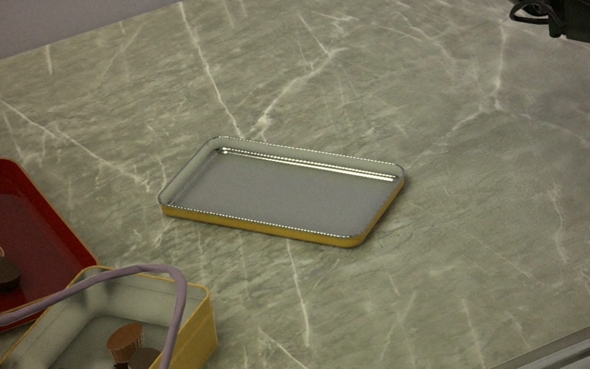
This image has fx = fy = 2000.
So how far away from us is the point at (240, 39) in this picture? Answer in a sentence.
=> That's 2.00 meters.
Estimate depth: the shallow rectangular tray at (239, 184). Answer in a sentence.
=> It's 1.77 meters away.
For this image, is the point at (551, 61) less than 0.92 meters away from the camera? Return a boolean.
=> false
Depth reading at the brown oblong chocolate at (131, 332)? Tell me briefly.
=> 1.57 meters or so.
Where along the depth axis is the point at (342, 258), counting from the camera? Tell me briefly.
=> Maybe 1.66 meters.
Hey, which is nearer the camera, the point at (332, 308) or the point at (302, 2)? Tell me briefly.
=> The point at (332, 308), by the look of it.
Checking: how far is the point at (586, 334) from my camera right now? Tell me briefly.
=> 1.55 meters, roughly.
